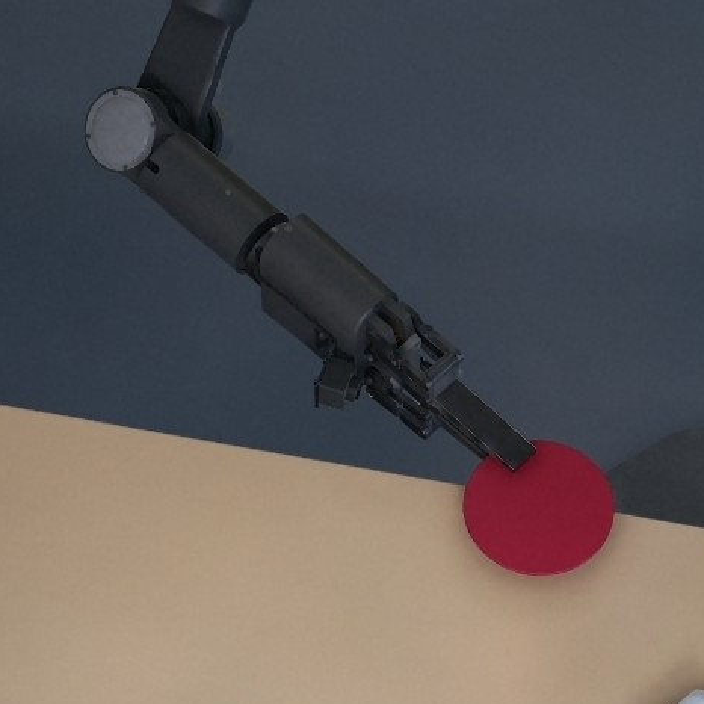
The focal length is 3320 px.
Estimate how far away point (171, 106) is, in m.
2.139
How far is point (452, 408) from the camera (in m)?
2.034
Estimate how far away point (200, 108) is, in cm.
215.0
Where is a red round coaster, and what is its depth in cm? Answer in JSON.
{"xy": [502, 520], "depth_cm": 201.3}
